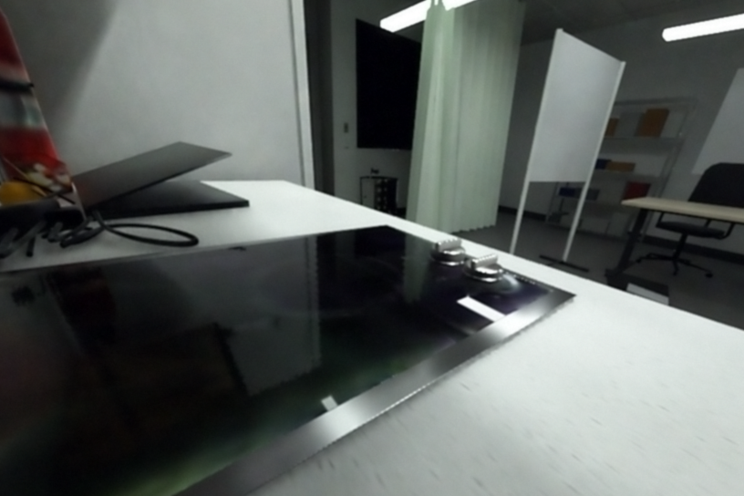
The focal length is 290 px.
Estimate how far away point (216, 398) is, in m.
0.14
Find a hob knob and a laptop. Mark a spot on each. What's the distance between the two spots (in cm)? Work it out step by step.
Hob knob: pixel (482, 273), depth: about 29.3 cm
Laptop: pixel (140, 178), depth: about 48.4 cm
Difference across the image: about 54.3 cm
Depth difference = 48.4 - 29.3 = 19.1 cm
Straight-line distance = sqrt(difference across the image^2 + depth difference^2) = sqrt(54.3^2 + 19.1^2) = 57.6 cm
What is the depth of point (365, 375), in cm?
16.4
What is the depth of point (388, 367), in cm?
17.1
